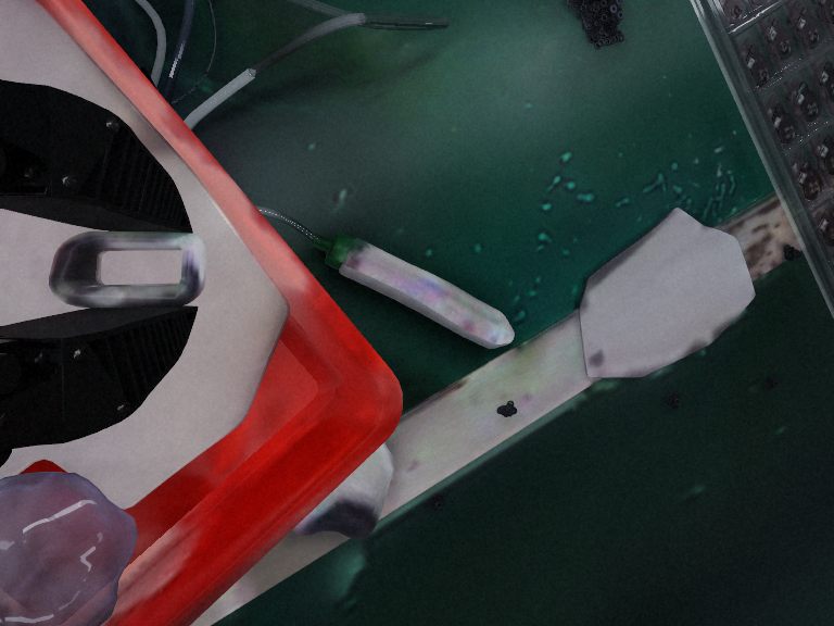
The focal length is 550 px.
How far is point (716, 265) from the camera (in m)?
0.40
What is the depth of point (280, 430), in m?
0.27
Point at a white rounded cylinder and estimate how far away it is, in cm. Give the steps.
Pixel: (460, 321)
Endpoints: (421, 313), (439, 277)
Size in the image = sqrt((439 - 421)^2 + (313 - 277)^2) = 40 px
Physical size ≈ 2.5 cm
Distance from the camera = focal length * physical size / size in the image = 550 * 2.5 / 40 = 34.4 cm
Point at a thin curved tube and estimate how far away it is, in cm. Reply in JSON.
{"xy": [374, 21], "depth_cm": 27.5}
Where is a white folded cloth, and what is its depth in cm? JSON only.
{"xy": [696, 301], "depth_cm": 39.9}
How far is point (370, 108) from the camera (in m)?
0.34
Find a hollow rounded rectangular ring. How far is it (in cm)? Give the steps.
Pixel: (85, 275)
Endpoints: (127, 231), (127, 307)
Size in the image = 307 - 231 = 76 px
Physical size ≈ 2.3 cm
Distance from the camera = focal length * physical size / size in the image = 550 * 2.3 / 76 = 16.6 cm
